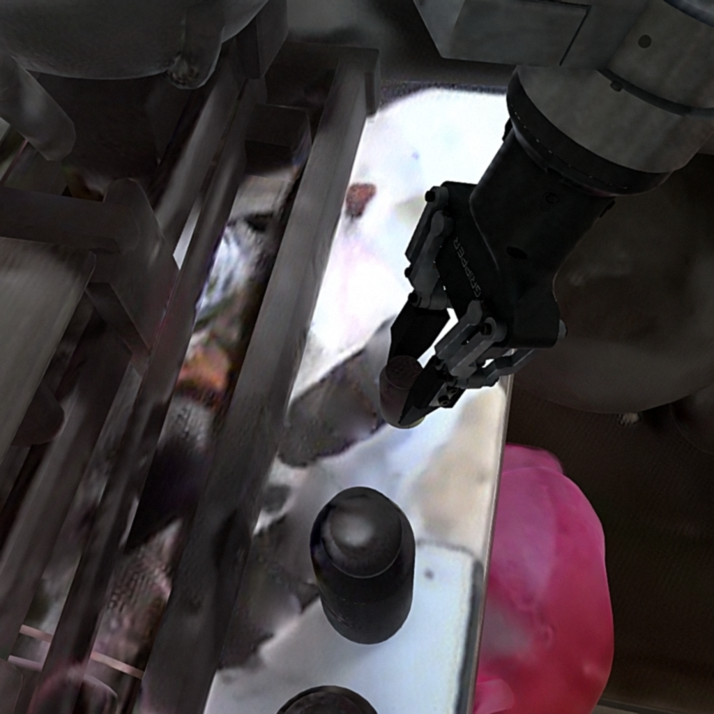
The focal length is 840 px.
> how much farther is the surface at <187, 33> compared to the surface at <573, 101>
8.7 centimetres
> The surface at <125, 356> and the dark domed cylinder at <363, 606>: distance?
16.8 centimetres
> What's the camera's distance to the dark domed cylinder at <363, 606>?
35.6 centimetres
